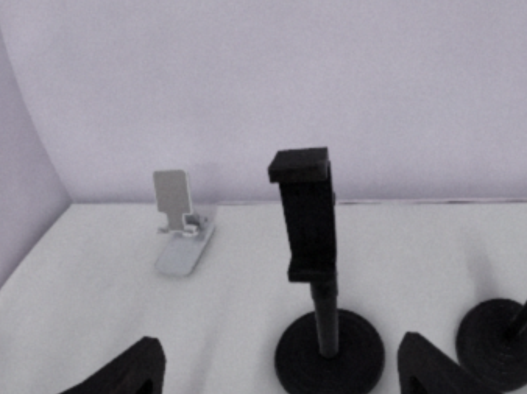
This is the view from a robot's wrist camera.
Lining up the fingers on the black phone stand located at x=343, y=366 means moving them 5.9 centimeters right and 15.7 centimeters down.
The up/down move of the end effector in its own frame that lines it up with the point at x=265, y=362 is 18.3 centimeters down.
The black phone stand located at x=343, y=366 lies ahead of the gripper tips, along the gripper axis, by 10.1 centimeters.
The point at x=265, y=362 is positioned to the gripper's left.
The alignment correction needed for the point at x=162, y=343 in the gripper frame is 14.3 centimeters left and 19.7 centimeters down.
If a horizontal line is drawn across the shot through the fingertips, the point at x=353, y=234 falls above it.
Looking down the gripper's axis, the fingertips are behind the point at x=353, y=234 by 29.9 centimeters.
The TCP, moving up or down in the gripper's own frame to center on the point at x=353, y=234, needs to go 12.4 centimeters down.
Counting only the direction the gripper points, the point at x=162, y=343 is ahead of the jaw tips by 15.5 centimeters.
